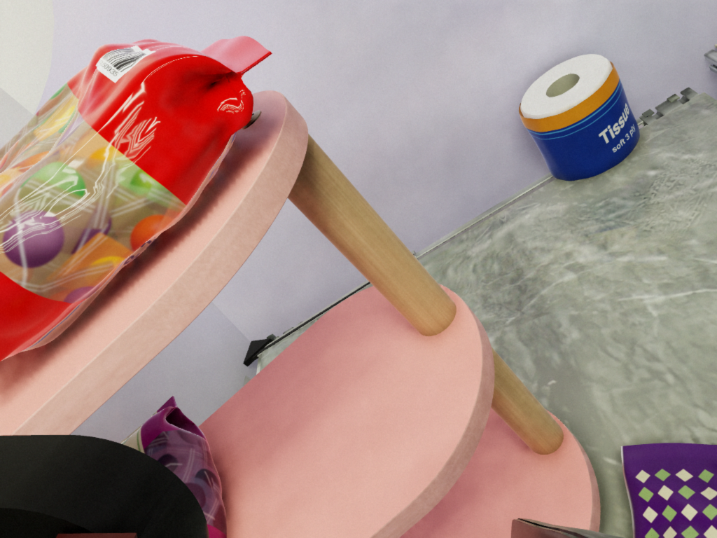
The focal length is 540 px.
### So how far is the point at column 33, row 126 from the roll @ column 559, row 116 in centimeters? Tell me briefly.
Roughly 48.9 centimetres in a straight line.

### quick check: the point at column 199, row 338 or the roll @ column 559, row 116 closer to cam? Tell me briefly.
Going with the roll @ column 559, row 116.

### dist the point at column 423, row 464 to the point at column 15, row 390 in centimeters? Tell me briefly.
Around 18.9 centimetres.

